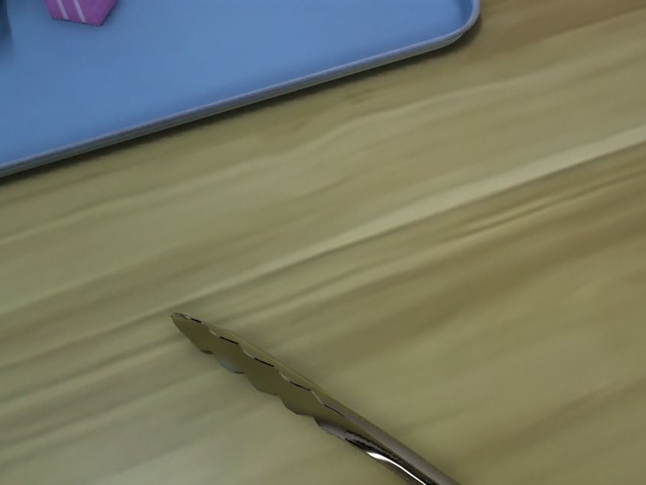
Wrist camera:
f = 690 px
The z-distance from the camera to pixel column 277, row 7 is 0.378 metres.
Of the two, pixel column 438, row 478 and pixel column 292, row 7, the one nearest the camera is pixel column 438, row 478.
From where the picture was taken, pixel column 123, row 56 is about 0.360 metres away.
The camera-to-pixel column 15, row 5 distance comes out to 0.384 metres.
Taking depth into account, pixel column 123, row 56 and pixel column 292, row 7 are 0.094 metres apart.
